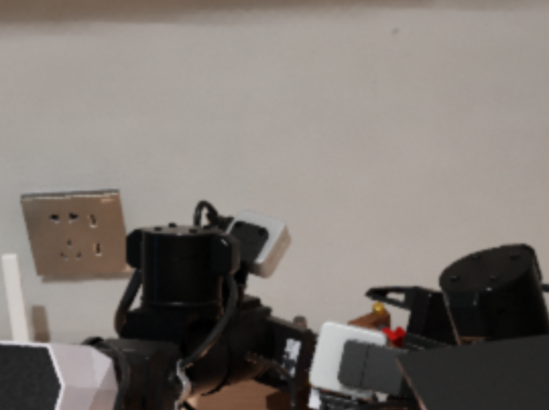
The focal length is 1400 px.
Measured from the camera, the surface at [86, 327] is 1314mm away.
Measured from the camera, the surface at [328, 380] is 851mm away.
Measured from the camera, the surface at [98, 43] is 1137mm away.
